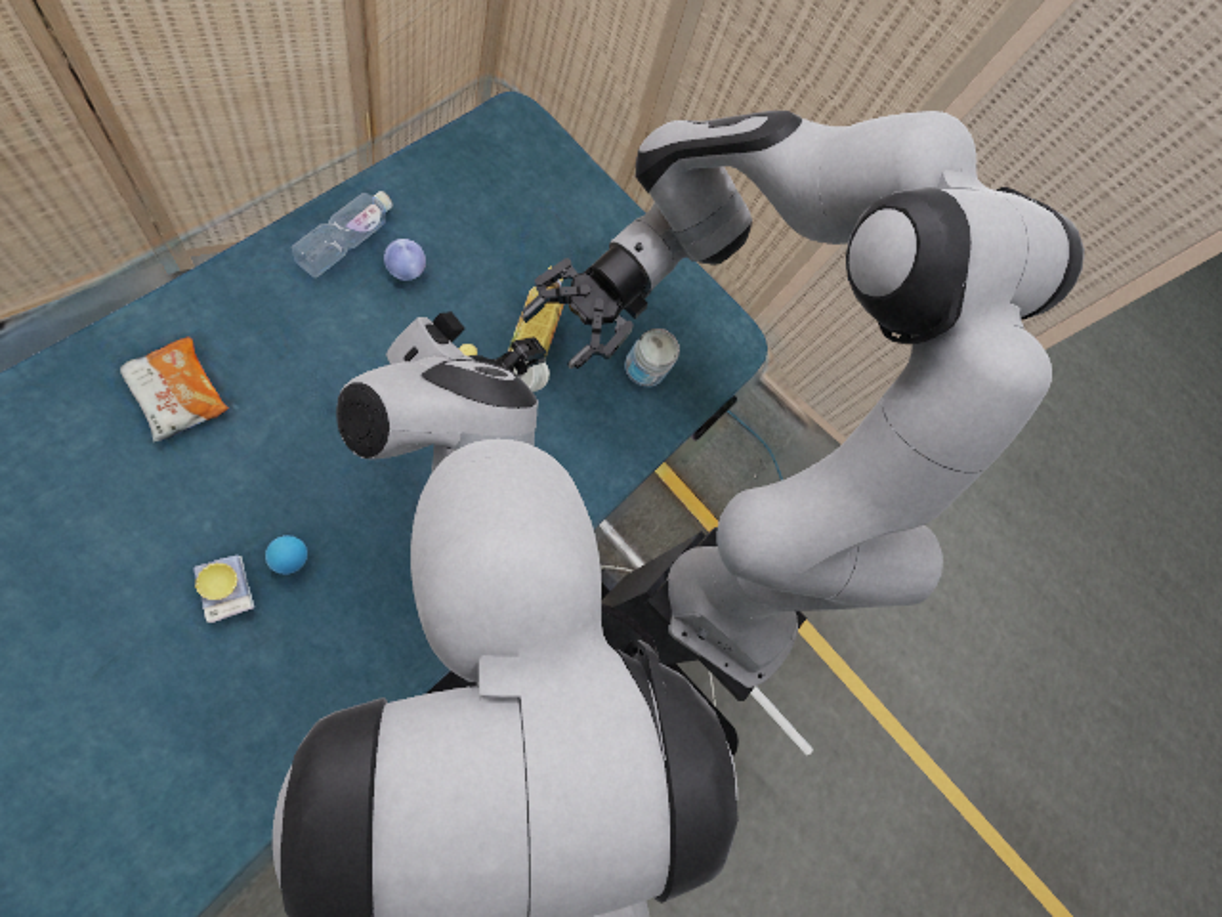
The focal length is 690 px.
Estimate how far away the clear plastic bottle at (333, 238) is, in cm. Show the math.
True size ≈ 16.1 cm
Opposite edges: (299, 265), (381, 203)
Size in the image = √((381 - 299)² + (265 - 203)²) = 103 px
Depth = focal length · true size / size in the image = 690 · 16.1 / 103 = 107.9 cm
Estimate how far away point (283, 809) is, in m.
0.291
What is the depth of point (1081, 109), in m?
1.134
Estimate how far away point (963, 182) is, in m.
0.586
